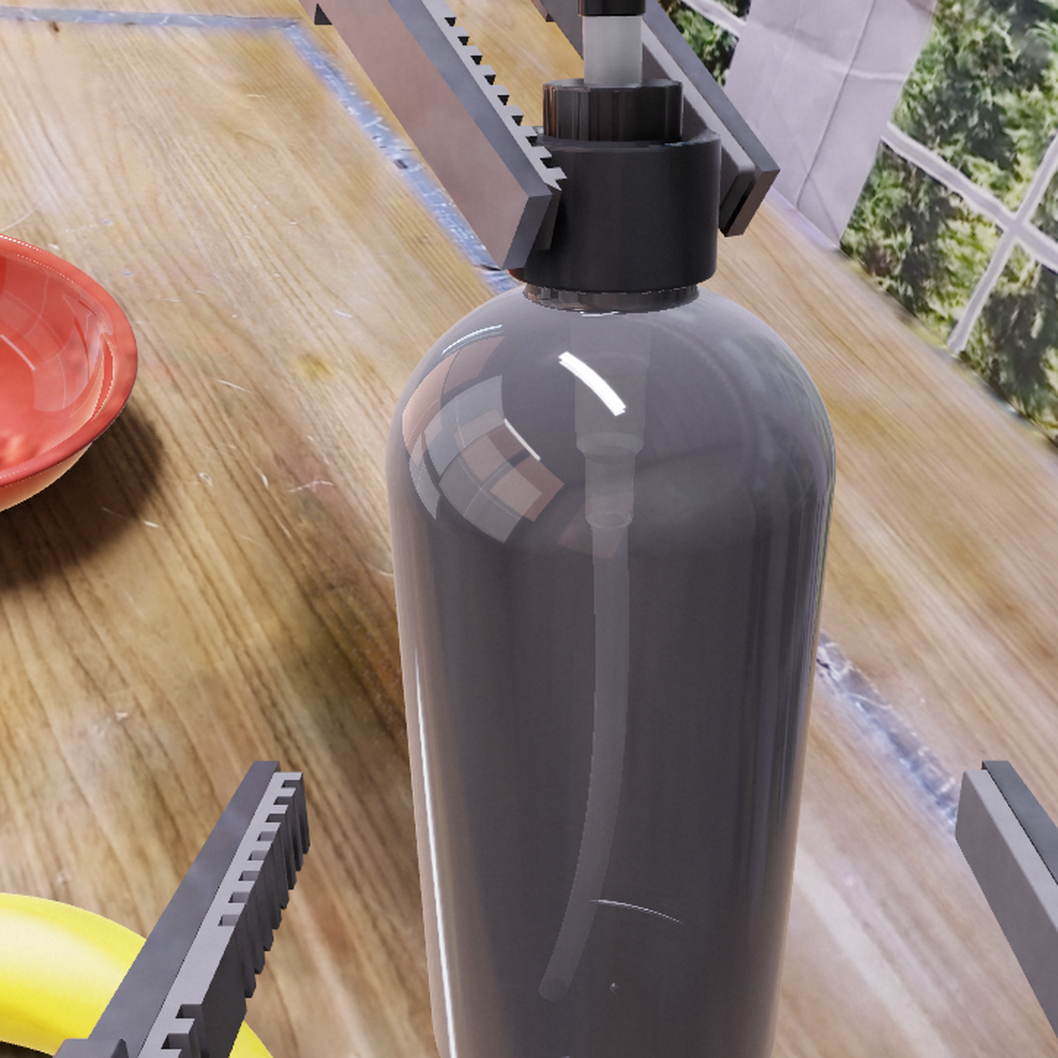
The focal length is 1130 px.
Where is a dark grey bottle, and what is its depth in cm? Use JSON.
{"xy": [656, 438], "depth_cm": 14.6}
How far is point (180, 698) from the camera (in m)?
0.411
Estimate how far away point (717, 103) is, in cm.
16.6
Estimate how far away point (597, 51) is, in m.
0.149
